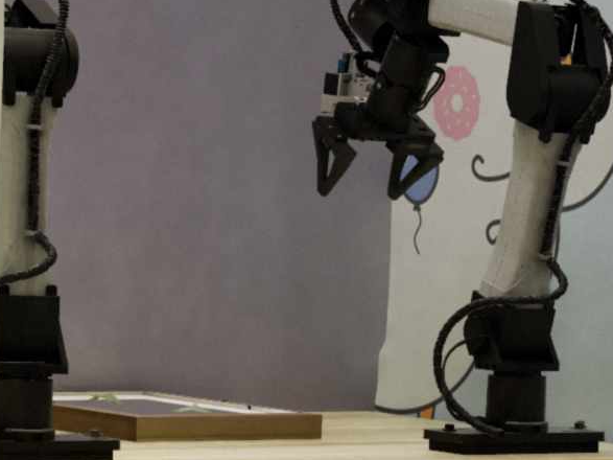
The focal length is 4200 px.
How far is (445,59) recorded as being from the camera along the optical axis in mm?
4584

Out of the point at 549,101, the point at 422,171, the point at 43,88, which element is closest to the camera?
the point at 43,88

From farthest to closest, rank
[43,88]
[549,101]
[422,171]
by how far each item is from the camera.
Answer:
[422,171] → [549,101] → [43,88]

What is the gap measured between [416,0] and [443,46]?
0.064 meters

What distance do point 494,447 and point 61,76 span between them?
0.655 m

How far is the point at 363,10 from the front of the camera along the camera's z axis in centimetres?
465.2

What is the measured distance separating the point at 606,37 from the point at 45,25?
615 mm

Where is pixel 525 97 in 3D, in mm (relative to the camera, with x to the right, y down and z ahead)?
(228, -137, 4368)

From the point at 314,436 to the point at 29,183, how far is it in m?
0.577

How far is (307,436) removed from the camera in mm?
4493

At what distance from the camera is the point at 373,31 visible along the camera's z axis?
15.196 ft

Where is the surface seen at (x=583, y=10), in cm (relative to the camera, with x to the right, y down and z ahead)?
(28.9, -22.8, 437.9)

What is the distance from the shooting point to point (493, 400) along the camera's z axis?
4.430 metres

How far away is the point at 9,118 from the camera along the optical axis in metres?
4.064

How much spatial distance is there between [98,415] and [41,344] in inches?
13.57

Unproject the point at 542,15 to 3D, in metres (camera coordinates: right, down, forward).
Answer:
(0.245, -0.223, 4.368)

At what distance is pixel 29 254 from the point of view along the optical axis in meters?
4.076

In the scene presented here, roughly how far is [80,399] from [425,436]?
43.7 centimetres

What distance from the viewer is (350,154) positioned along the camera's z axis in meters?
4.604

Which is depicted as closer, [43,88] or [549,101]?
[43,88]

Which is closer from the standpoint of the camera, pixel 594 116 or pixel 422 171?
pixel 594 116

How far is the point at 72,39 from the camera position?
4097 millimetres

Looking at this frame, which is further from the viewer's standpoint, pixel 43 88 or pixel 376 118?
pixel 376 118
